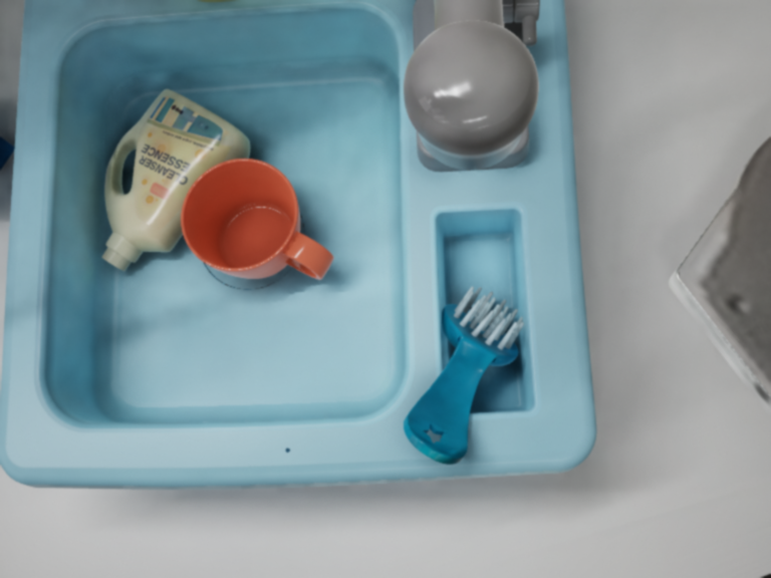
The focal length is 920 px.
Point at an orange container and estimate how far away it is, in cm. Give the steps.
Position in the image: (232, 229)
Edge pixels: (211, 167), (274, 273)
Apparent span = sqrt((274 - 211)^2 + (273 - 167)^2) = 123 px
Real span: about 6.1 cm
Distance from the camera = focal length * real span / apparent span = 920 * 6.1 / 123 = 45.6 cm
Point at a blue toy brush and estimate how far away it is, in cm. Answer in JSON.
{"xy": [436, 406], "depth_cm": 38.8}
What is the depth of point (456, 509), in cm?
47.8
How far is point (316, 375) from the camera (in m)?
0.461
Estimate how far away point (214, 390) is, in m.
0.464
